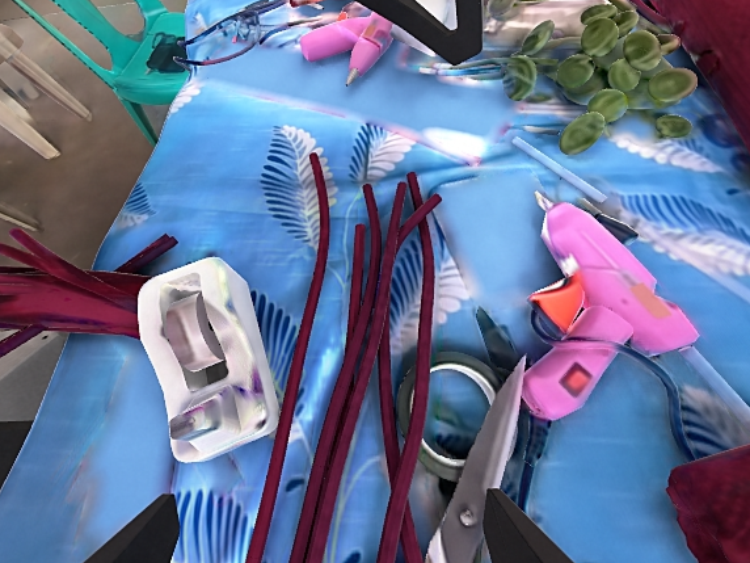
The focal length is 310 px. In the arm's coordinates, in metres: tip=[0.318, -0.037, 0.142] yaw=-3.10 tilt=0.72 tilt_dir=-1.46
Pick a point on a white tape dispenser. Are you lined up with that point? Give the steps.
White tape dispenser: pixel (217, 312)
Going straight down, the gripper lands at: (350, 457)
Error right in the picture: about -0.070 m
Error up in the picture: about 0.070 m
Picture right, in the arm's axes = (cos(yaw), sin(yaw)) = (cos(-3.10), sin(-3.10)) = (-0.999, -0.042)
Picture up, in the arm's axes = (-sin(yaw), cos(yaw)) = (0.042, -0.999)
Move = error right * picture right + error up * picture up = -0.070 * (-0.999, -0.042) + 0.070 * (0.042, -0.999) = (0.073, -0.067) m
New position = tip + move = (0.318, -0.037) + (0.073, -0.067) = (0.391, -0.104) m
Length of the move = sqrt(0.073^2 + (-0.067)^2) = 0.099 m
Lined up (within 0.02 m)? 0.099 >= 0.02, so no
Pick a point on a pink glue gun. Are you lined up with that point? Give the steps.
Pink glue gun: pixel (598, 255)
Going straight down, the gripper lands at: (350, 457)
Error right in the picture: about 0.149 m
Error up in the picture: about 0.104 m
Picture right, in the arm's axes = (cos(yaw), sin(yaw)) = (cos(-3.10), sin(-3.10)) = (-0.999, -0.042)
Picture up, in the arm's axes = (-sin(yaw), cos(yaw)) = (0.042, -0.999)
Move = error right * picture right + error up * picture up = 0.149 * (-0.999, -0.042) + 0.104 * (0.042, -0.999) = (-0.144, -0.110) m
New position = tip + move = (0.318, -0.037) + (-0.144, -0.110) = (0.174, -0.147) m
Length of the move = sqrt((-0.144)^2 + (-0.110)^2) = 0.181 m
Lined up (within 0.02 m)? 0.181 >= 0.02, so no
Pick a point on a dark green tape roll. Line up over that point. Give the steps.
Dark green tape roll: pixel (453, 362)
Going straight down, the gripper lands at: (350, 457)
Error right in the picture: about 0.059 m
Error up in the picture: about 0.047 m
Picture right, in the arm's axes = (cos(yaw), sin(yaw)) = (cos(-3.10), sin(-3.10)) = (-0.999, -0.042)
Picture up, in the arm's axes = (-sin(yaw), cos(yaw)) = (0.042, -0.999)
Move = error right * picture right + error up * picture up = 0.059 * (-0.999, -0.042) + 0.047 * (0.042, -0.999) = (-0.057, -0.049) m
New position = tip + move = (0.318, -0.037) + (-0.057, -0.049) = (0.261, -0.086) m
Length of the move = sqrt((-0.057)^2 + (-0.049)^2) = 0.075 m
Already lined up (within 0.02 m)? 0.075 >= 0.02, so no
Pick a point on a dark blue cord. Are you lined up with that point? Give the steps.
Dark blue cord: pixel (677, 428)
Going straight down, the gripper lands at: (350, 457)
Error right in the picture: about 0.168 m
Error up in the picture: about 0.015 m
Picture right, in the arm's axes = (cos(yaw), sin(yaw)) = (cos(-3.10), sin(-3.10)) = (-0.999, -0.042)
Picture up, in the arm's axes = (-sin(yaw), cos(yaw)) = (0.042, -0.999)
Move = error right * picture right + error up * picture up = 0.168 * (-0.999, -0.042) + 0.015 * (0.042, -0.999) = (-0.167, -0.022) m
New position = tip + move = (0.318, -0.037) + (-0.167, -0.022) = (0.151, -0.059) m
Length of the move = sqrt((-0.167)^2 + (-0.022)^2) = 0.168 m
Lined up (within 0.02 m)? 0.168 >= 0.02, so no
